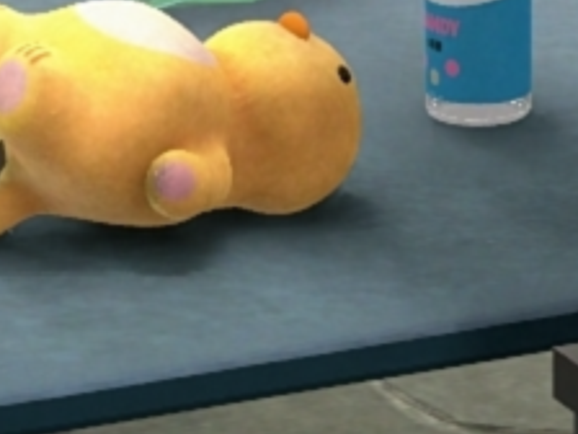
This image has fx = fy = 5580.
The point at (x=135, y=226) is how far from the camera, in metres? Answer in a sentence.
The picture puts the point at (x=135, y=226) at a depth of 2.68 m.
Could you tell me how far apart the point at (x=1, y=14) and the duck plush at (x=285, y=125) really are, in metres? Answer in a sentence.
The distance of the point at (x=1, y=14) from the duck plush at (x=285, y=125) is about 0.14 m.
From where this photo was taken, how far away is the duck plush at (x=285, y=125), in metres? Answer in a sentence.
From the viewpoint of this photo, the duck plush at (x=285, y=125) is 2.66 m away.
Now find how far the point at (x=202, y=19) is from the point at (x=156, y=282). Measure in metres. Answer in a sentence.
The distance from the point at (x=156, y=282) to the point at (x=202, y=19) is 0.45 m.
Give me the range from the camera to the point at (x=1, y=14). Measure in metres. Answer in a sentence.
The camera is separated from the point at (x=1, y=14) by 2.65 m.
